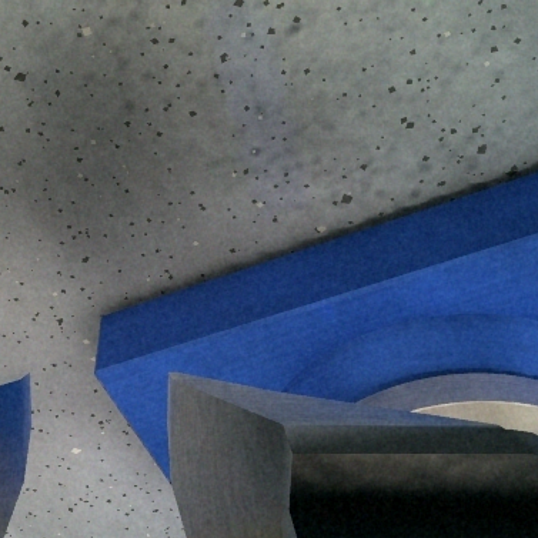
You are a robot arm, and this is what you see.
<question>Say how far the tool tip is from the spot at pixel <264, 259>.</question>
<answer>8.8 centimetres</answer>
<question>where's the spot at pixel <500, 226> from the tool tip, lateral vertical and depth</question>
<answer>8.6 centimetres to the right, 1.5 centimetres up, 5.1 centimetres forward</answer>
